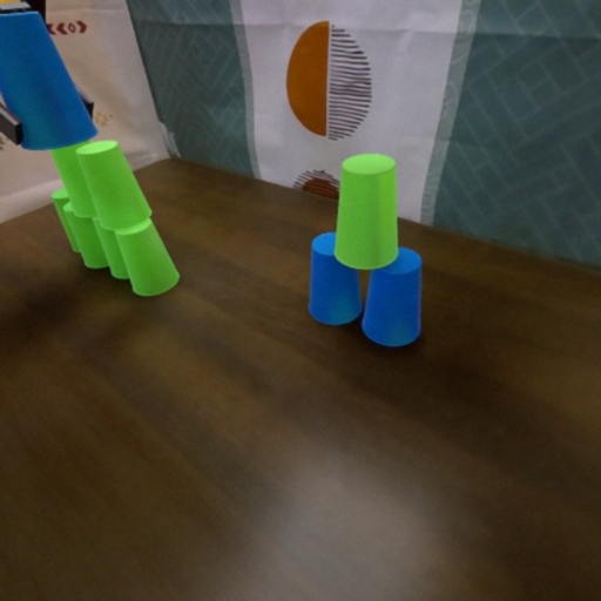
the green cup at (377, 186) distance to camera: 0.29 m
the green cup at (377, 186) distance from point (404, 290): 0.10 m
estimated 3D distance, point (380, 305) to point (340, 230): 0.08 m
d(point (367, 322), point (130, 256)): 0.28 m
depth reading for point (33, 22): 0.26 m
